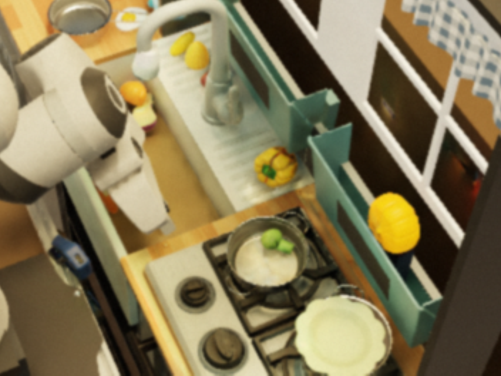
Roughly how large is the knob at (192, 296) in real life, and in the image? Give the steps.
Real size ≈ 3.6 cm
Edges: (185, 304), (206, 283)
Size in the image = √((206 - 185)² + (304 - 283)²) = 30 px
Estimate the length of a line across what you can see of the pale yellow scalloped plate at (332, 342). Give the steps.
Real size ≈ 9.5 cm
Edges: (296, 336), (384, 336)
Size in the image = 384 - 296 = 88 px
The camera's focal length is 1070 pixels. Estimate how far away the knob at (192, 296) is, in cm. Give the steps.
Depth = focal length · real size / size in the image = 1070 · 3.6 / 30 = 128.4 cm
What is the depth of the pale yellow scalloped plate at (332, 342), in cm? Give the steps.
Depth = focal length · real size / size in the image = 1070 · 9.5 / 88 = 115.5 cm
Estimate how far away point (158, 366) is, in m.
1.465
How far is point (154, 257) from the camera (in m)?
1.334
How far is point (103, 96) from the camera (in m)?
1.208
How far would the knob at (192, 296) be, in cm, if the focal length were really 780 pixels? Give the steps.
Depth = focal length · real size / size in the image = 780 · 3.6 / 30 = 93.6 cm
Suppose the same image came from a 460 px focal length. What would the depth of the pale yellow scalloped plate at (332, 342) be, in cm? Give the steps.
Depth = focal length · real size / size in the image = 460 · 9.5 / 88 = 49.7 cm
